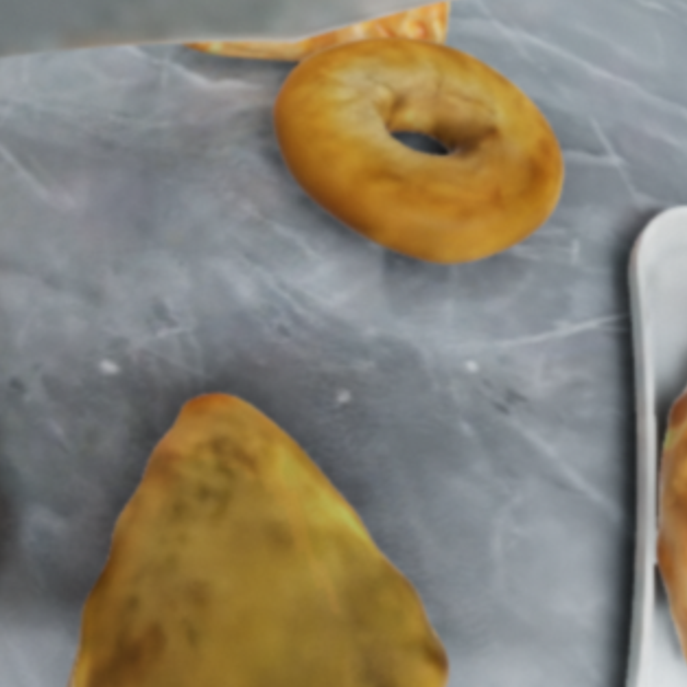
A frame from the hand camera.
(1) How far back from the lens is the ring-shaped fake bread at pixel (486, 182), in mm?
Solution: around 190 mm
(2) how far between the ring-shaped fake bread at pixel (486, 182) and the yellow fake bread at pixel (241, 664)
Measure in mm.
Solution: around 148 mm
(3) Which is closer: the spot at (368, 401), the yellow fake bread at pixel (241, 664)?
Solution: the yellow fake bread at pixel (241, 664)
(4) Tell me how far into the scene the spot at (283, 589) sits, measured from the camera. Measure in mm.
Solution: around 123 mm
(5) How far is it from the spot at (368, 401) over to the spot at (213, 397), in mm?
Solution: around 48 mm
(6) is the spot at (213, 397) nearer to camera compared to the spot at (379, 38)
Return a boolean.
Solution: true
